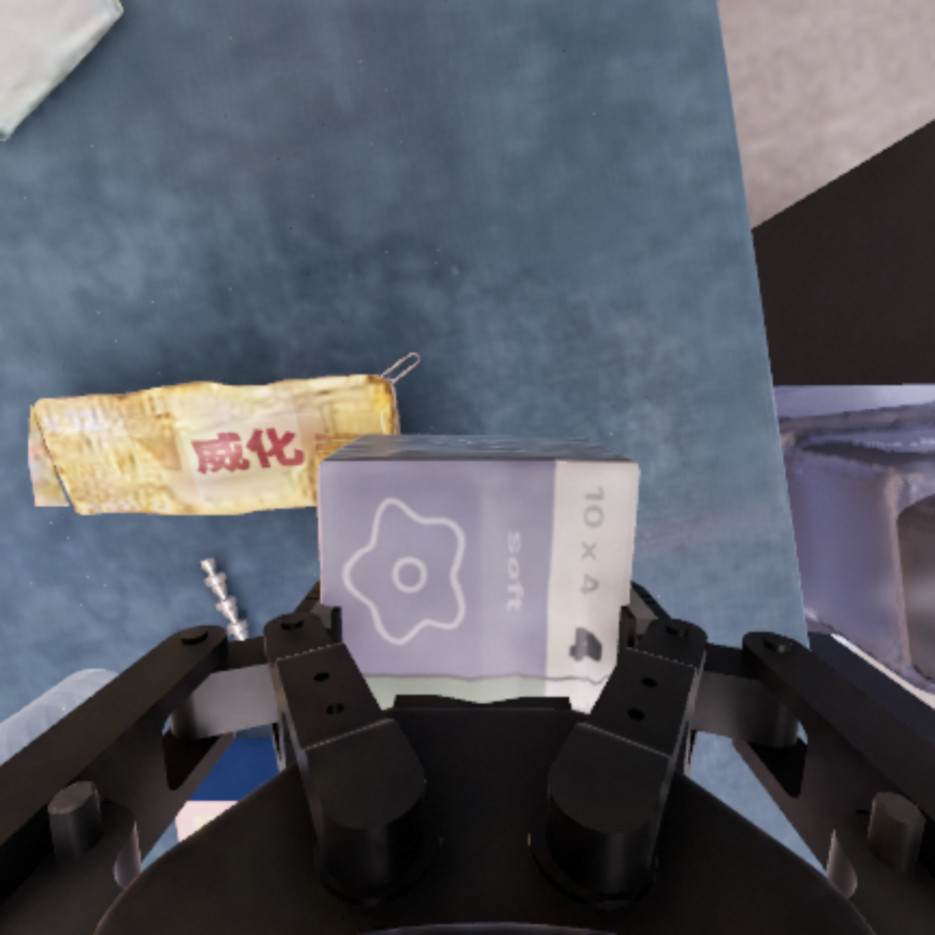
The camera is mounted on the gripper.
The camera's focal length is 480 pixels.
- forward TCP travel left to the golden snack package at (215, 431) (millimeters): 81
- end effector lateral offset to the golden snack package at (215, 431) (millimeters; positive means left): 123
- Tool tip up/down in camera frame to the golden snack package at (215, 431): up
